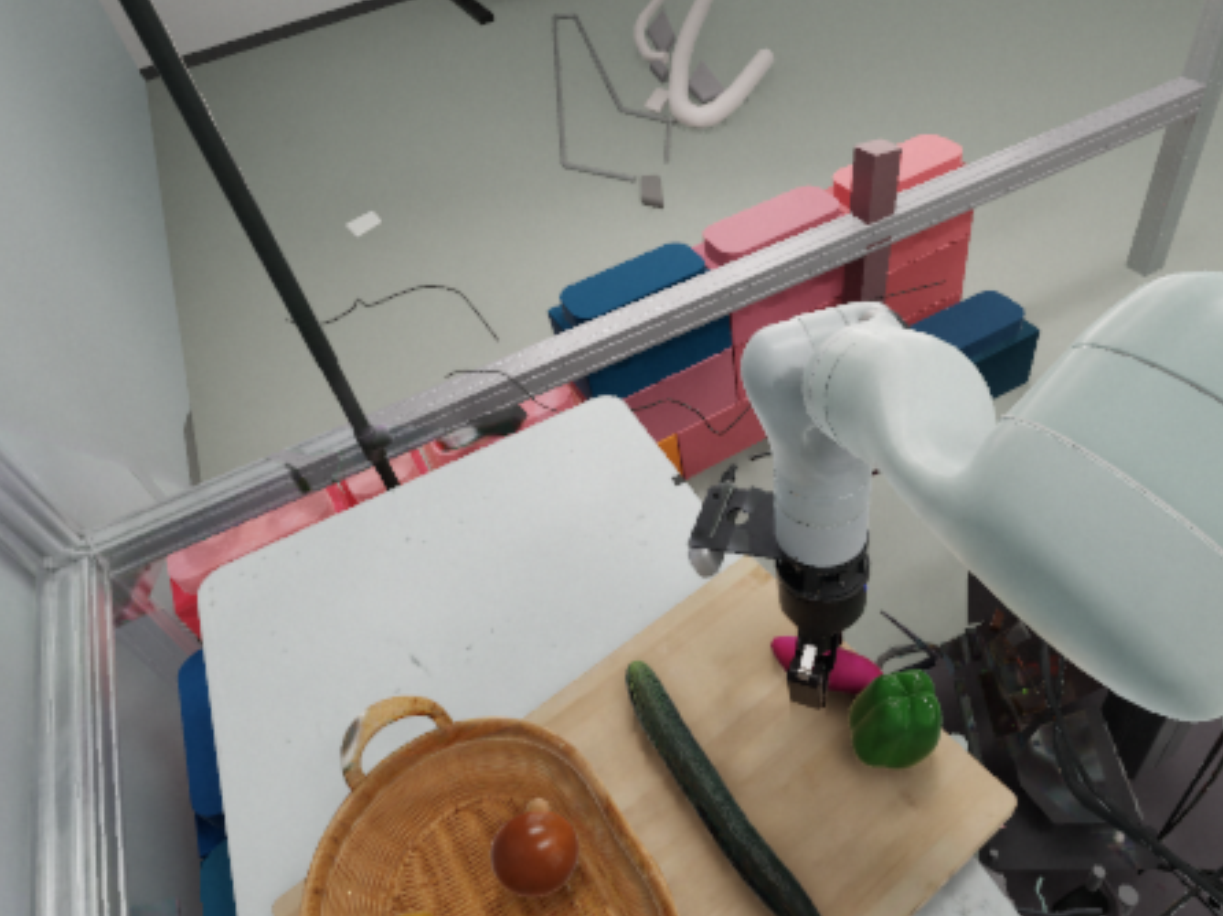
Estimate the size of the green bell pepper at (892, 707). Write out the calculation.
True size ≈ 8.4 cm
Edges: (887, 674), (902, 767)
Size in pixels = √((902 − 887)² + (767 − 674)²) = 94 px
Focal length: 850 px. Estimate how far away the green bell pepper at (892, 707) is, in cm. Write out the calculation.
Distance = focal length × true size ÷ size in pixels = 850 × 8.4 ÷ 94 = 76.0 cm
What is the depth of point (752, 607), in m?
0.90
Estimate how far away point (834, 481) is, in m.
0.57
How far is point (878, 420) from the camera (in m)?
0.35
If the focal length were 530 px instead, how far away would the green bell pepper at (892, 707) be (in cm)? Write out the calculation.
Distance = focal length × true size ÷ size in pixels = 530 × 8.4 ÷ 94 = 47.4 cm
